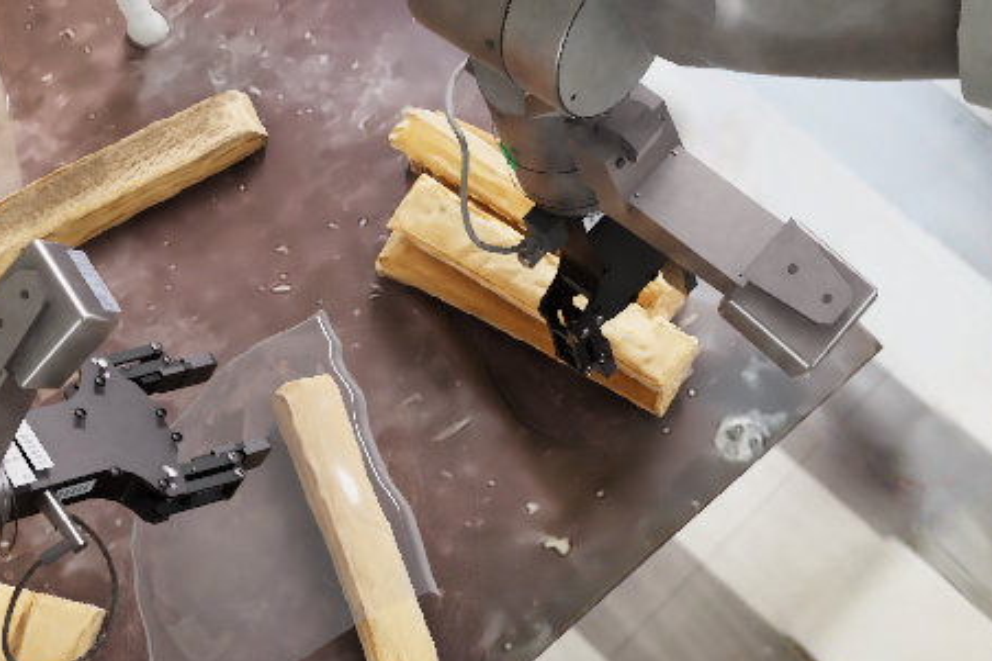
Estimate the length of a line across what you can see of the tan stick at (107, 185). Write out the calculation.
Actual size ≈ 4.2 cm
Opposite edges: (92, 154), (125, 219)
Size in pixels = √((125 − 92)² + (219 − 154)²) = 73 px
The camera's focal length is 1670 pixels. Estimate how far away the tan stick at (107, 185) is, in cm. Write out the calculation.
Distance from the camera = focal length × actual size / size in pixels = 1670 × 4.2 / 73 = 96.1 cm
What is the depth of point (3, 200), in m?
0.976
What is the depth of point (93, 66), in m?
1.029
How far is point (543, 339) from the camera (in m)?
0.923
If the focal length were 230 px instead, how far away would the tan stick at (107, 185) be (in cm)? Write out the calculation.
Distance from the camera = focal length × actual size / size in pixels = 230 × 4.2 / 73 = 13.2 cm
